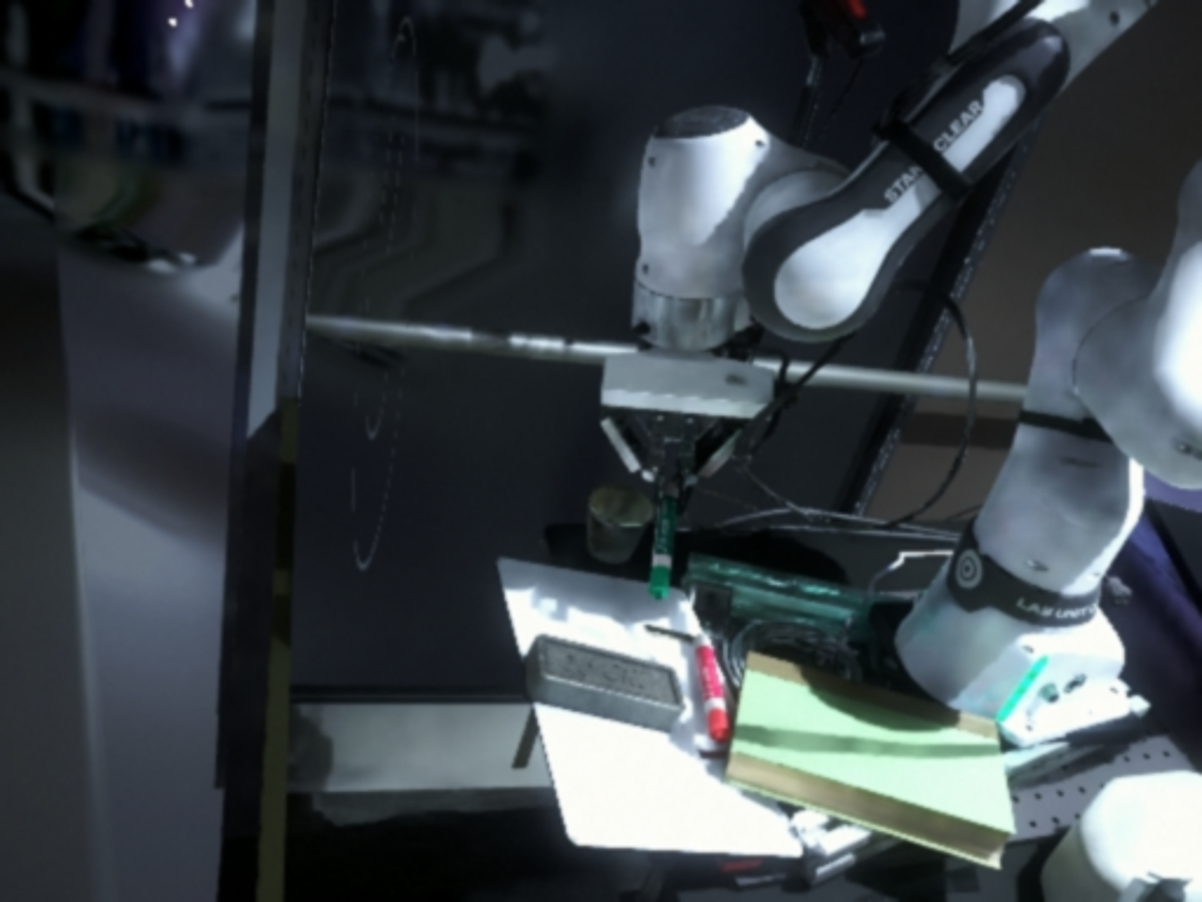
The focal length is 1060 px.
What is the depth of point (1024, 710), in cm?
93.1
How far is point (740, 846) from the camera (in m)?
0.78
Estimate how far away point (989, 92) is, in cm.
67.1
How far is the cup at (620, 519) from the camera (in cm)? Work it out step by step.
True span ≈ 8.6 cm
Endpoints: (620, 483), (620, 566)
Span in the image = 566 - 483 = 83 px
Depth = focal length · true span / span in the image = 1060 · 8.6 / 83 = 109.8 cm
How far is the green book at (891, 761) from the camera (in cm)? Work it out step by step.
True span ≈ 21.8 cm
Endpoints: (734, 711), (1009, 799)
Span in the image = √((1009 - 734)² + (799 - 711)²) = 289 px
Depth = focal length · true span / span in the image = 1060 · 21.8 / 289 = 80.0 cm
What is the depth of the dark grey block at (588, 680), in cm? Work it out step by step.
True span ≈ 13.3 cm
Endpoints: (523, 664), (685, 704)
Span in the image = √((685 - 523)² + (704 - 664)²) = 167 px
Depth = focal length · true span / span in the image = 1060 · 13.3 / 167 = 84.4 cm
